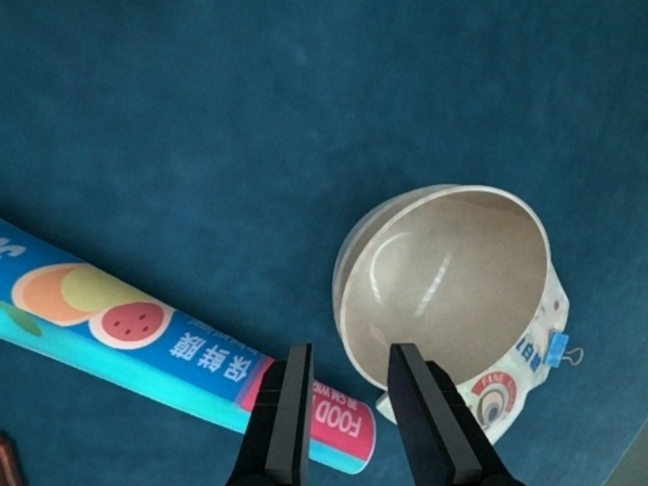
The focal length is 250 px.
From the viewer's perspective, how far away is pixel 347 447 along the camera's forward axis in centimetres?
17.4

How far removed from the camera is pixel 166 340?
0.140 metres

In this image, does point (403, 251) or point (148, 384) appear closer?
point (148, 384)

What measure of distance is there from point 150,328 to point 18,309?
0.176ft

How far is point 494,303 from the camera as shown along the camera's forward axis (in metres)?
0.162

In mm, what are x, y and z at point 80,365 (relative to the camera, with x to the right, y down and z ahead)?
(-125, 63, 128)

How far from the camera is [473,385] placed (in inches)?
8.14

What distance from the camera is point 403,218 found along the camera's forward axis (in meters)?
0.164

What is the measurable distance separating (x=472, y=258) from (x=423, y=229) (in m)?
0.039

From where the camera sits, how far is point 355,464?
177mm

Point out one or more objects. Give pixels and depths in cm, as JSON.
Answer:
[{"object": "beige bowl", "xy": [450, 245], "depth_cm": 17.7}, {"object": "blue binder clip", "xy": [555, 349], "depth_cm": 22.8}]

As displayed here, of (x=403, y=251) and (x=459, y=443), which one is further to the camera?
(x=403, y=251)

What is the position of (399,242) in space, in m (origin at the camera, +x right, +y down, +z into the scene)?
(0.053, 0.000, 0.176)

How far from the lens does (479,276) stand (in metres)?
0.171

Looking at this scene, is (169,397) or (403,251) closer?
(169,397)

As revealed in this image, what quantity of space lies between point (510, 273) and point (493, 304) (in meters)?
0.023

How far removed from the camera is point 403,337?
175 mm

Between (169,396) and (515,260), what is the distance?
215 mm
